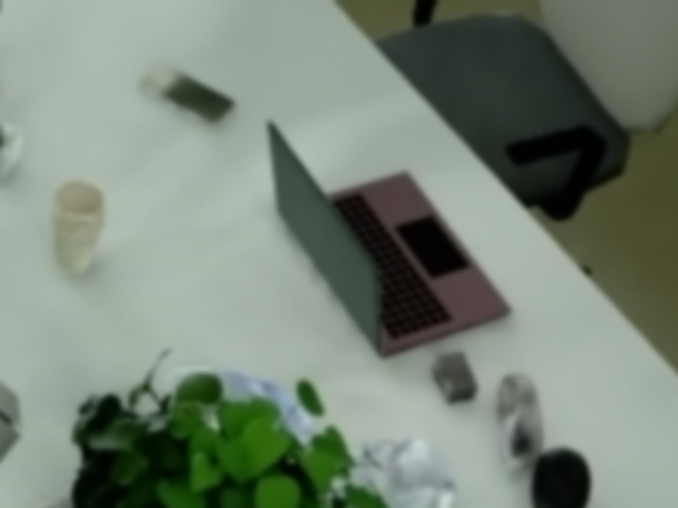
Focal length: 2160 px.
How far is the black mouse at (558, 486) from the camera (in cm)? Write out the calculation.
Actual size ≈ 8.5 cm
Edge pixels: (530, 486), (590, 486)
Apparent size = 590 - 530 = 60 px
Distance = focal length · actual size / apparent size = 2160 · 8.5 / 60 = 306.0 cm
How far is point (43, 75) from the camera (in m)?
3.471
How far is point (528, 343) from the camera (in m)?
3.313
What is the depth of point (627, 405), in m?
3.273
